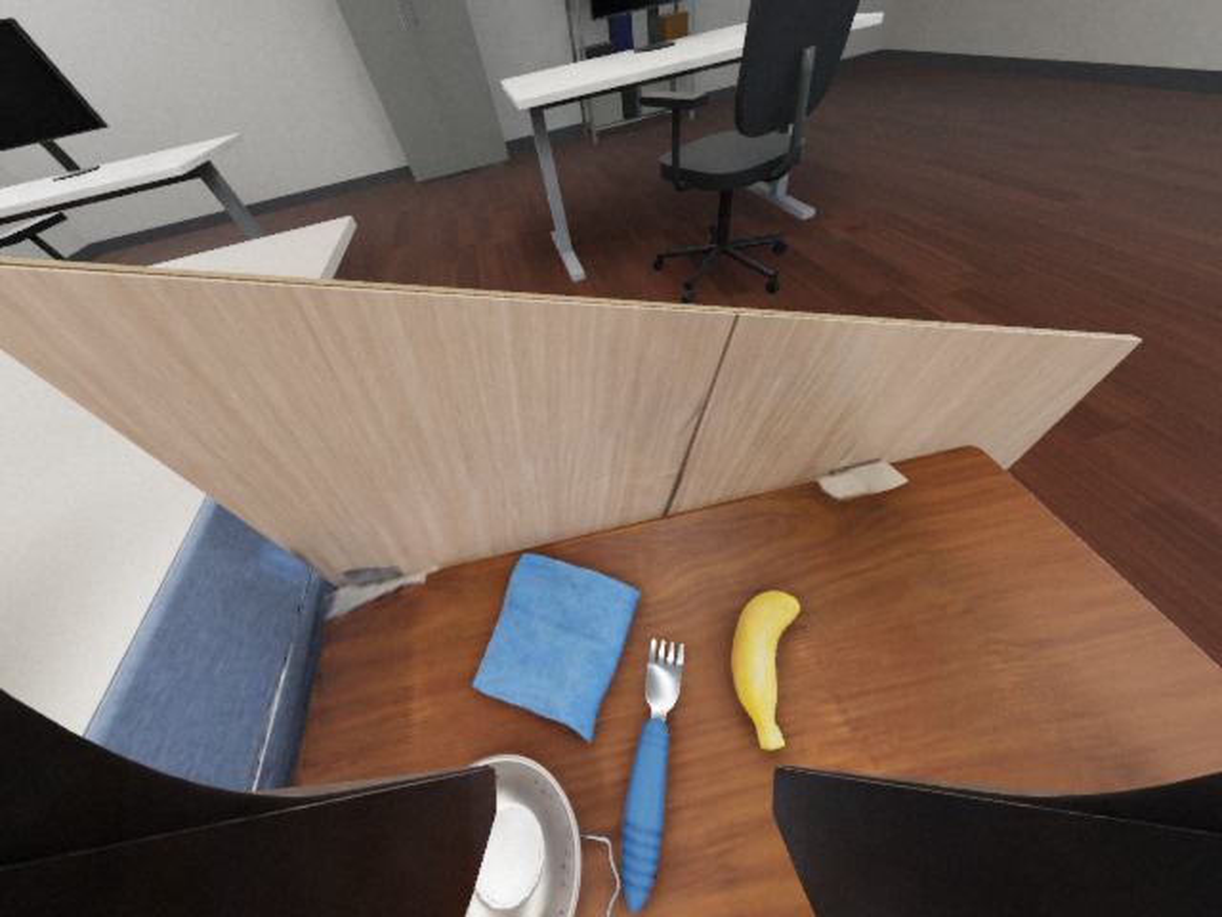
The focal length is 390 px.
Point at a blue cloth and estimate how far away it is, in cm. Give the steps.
Location: (552, 663)
Edge pixels: (497, 622), (616, 665)
Size in the image = sqrt((616 - 497)**2 + (665 - 622)**2) = 127 px
Physical size ~ 10.5 cm
Depth = focal length * physical size / size in the image = 390 * 10.5 / 127 = 32.2 cm
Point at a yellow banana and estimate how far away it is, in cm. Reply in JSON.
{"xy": [764, 635], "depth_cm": 27.3}
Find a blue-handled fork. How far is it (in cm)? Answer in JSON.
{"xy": [636, 866], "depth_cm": 22.2}
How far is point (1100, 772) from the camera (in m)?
0.228
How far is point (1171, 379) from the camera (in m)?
1.134
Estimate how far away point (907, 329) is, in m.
0.261
